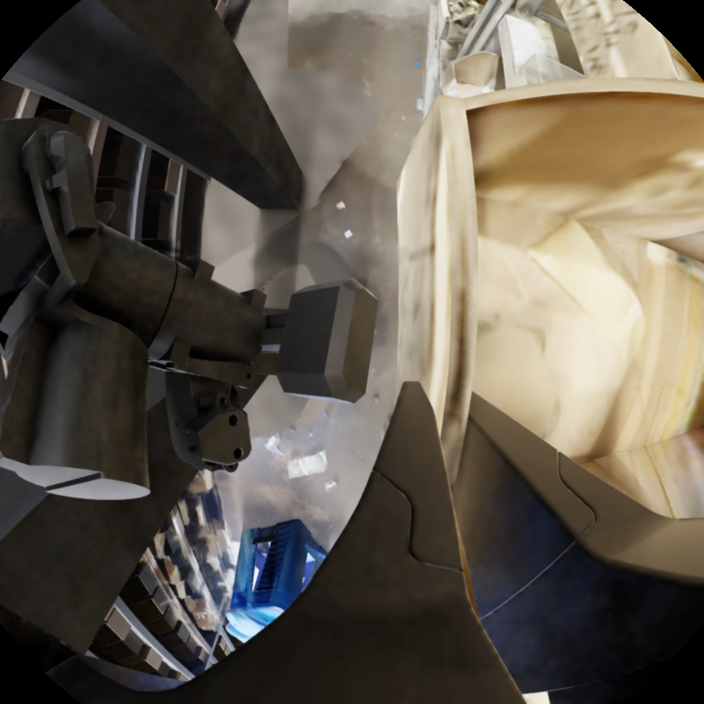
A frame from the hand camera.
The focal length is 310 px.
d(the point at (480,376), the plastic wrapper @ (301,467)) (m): 1.236
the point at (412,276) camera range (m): 0.081
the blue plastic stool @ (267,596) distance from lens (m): 0.915
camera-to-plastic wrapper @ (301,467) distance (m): 1.221
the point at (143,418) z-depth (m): 0.098
